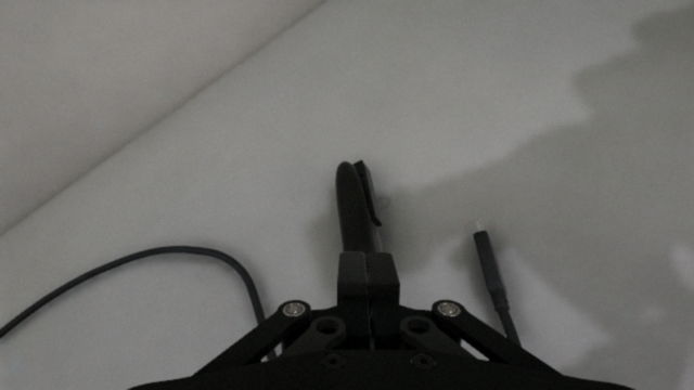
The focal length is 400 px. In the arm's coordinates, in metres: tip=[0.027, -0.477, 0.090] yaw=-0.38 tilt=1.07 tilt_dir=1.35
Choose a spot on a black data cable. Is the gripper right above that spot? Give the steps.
Black data cable: pixel (12, 324)
Where the gripper would land: (405, 353)
Offset right in the picture ~ -0.247 m
Offset up in the picture ~ 0.040 m
Picture right, in the arm's axes = (cos(yaw), sin(yaw)) = (cos(-0.38), sin(-0.38)) = (0.929, -0.371)
Picture up, in the arm's axes = (-sin(yaw), cos(yaw)) = (0.371, 0.929)
Move = offset right * picture right + offset up * picture up = -0.247 * (0.929, -0.371) + 0.040 * (0.371, 0.929) = (-0.215, 0.129) m
Target = tip + move = (0.027, -0.477) + (-0.215, 0.129) = (-0.188, -0.348) m
Length of the move = sqrt((-0.215)**2 + 0.129**2) = 0.251 m
Lined up (within 0.02 m)? 0.251 >= 0.02, so no
